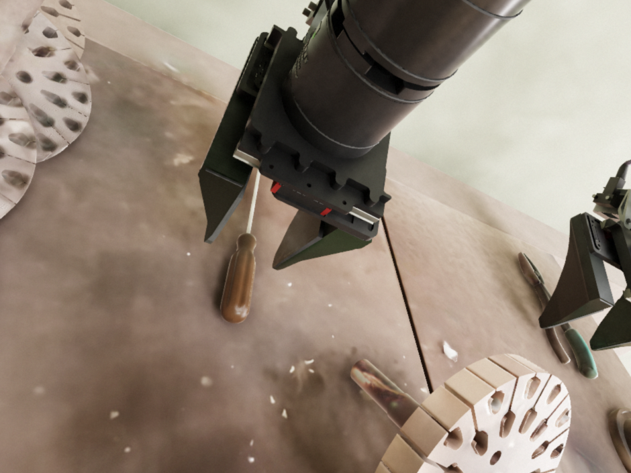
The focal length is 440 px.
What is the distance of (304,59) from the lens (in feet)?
0.63

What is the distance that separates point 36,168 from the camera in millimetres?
272

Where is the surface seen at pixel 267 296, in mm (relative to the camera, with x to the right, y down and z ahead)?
(-34, 42, 304)

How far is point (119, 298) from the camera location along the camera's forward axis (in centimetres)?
24.4

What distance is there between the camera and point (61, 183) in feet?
0.90

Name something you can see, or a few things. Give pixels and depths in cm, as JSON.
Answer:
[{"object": "slotted disc", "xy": [488, 420], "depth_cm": 18.9}, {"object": "pliers", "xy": [576, 343], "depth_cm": 48.7}]

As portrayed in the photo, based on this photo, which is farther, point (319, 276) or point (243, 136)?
point (319, 276)

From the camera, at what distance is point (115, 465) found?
0.626 feet

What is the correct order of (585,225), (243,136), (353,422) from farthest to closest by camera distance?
(585,225)
(353,422)
(243,136)

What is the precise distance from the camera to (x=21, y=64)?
0.27 meters

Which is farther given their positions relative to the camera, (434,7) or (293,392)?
(293,392)

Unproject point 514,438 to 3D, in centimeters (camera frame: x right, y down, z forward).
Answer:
(9.4, 9.5, 20.7)

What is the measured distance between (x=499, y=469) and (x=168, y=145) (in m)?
0.32

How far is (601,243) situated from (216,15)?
1.566ft

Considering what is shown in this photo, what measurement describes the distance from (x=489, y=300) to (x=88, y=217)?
393 mm

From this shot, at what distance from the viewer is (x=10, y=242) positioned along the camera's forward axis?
0.760ft

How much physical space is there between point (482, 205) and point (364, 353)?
0.42 meters

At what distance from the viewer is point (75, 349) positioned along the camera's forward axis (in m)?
0.21
